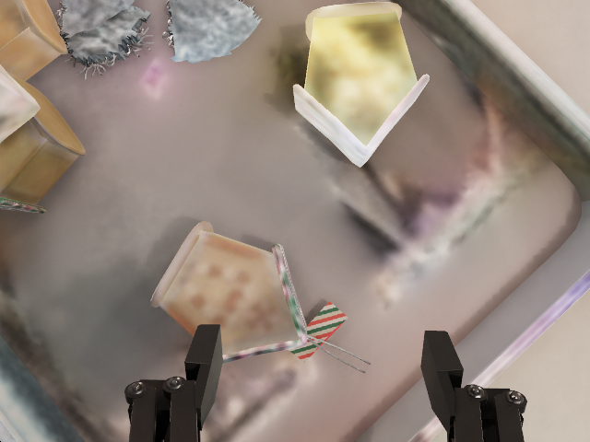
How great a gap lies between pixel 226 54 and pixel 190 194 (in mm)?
88

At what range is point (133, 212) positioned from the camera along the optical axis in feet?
1.098

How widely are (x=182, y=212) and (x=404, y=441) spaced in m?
0.176

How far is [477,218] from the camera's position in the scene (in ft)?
1.075

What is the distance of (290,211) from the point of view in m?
0.332

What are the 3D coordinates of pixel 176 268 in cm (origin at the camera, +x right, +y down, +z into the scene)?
(-6.0, 2.4, 28.5)

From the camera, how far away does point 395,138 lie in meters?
0.334

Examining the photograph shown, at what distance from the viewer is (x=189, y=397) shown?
0.500 feet

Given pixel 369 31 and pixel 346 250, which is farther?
pixel 346 250

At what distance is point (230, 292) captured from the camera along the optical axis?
0.938 ft

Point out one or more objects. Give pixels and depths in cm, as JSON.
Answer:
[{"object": "house ornament", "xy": [212, 271], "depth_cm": 28.7}]

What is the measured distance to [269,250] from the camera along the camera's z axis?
1.082 feet

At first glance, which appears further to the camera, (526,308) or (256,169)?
(256,169)

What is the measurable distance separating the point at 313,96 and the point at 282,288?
0.333 ft

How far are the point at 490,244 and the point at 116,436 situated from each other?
0.795 feet

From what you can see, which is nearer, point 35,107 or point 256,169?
point 35,107

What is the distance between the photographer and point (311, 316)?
32.5cm

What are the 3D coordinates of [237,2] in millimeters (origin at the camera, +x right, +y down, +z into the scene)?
(-34, -131, 336)
